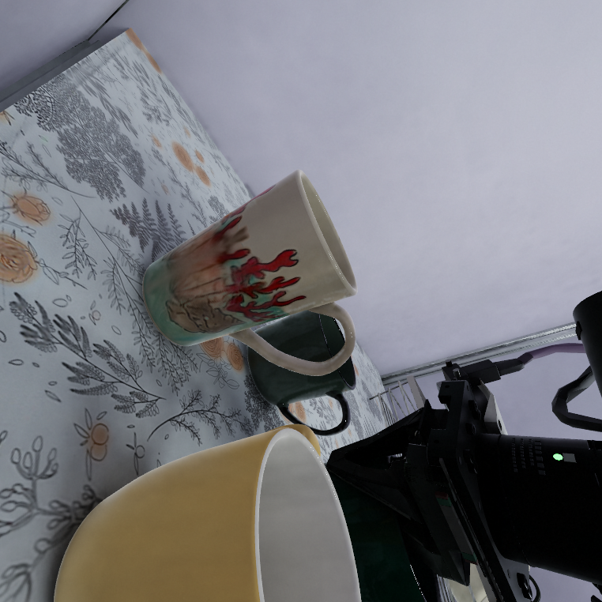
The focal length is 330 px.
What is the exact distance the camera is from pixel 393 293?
0.883 meters

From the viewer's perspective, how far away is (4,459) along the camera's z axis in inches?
4.79

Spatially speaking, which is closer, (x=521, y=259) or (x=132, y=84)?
(x=132, y=84)

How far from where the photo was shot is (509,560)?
0.663ft

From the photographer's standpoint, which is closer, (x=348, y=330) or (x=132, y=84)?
(x=348, y=330)

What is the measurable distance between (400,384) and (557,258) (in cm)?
46.3

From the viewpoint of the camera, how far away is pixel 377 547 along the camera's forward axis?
21.7cm

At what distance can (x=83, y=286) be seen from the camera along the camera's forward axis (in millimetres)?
181

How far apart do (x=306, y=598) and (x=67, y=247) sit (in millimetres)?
213

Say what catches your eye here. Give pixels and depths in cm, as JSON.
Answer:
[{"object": "beige cup", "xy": [264, 276], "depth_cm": 19.7}, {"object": "yellow cup", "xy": [182, 566], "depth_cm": 10.0}]

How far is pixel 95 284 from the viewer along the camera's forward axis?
0.626 feet

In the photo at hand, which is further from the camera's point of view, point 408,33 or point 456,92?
point 456,92

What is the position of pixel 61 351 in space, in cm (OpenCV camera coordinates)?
(-12.8, 2.5, 15.7)

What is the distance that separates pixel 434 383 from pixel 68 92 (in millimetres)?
1204

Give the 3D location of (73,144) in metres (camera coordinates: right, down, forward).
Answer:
(-0.171, -0.119, 0.208)

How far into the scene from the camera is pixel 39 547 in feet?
0.415

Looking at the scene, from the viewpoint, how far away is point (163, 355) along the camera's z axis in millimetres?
229
